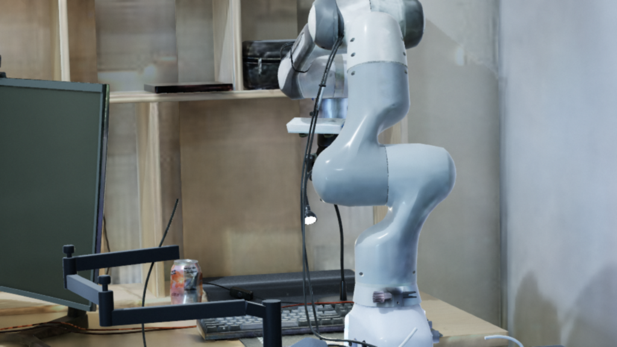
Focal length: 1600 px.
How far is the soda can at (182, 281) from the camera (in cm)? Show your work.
Actual size ≈ 7.1 cm
Edges: (170, 282), (202, 281)
Size in the image = √((202 − 170)² + (282 − 281)²) = 32 px
Depth = focal length × actual size ÷ size in the image = 1600 × 7.1 ÷ 32 = 355.0 cm
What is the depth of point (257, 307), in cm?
250.2
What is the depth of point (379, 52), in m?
2.852
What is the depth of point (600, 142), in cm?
361.3
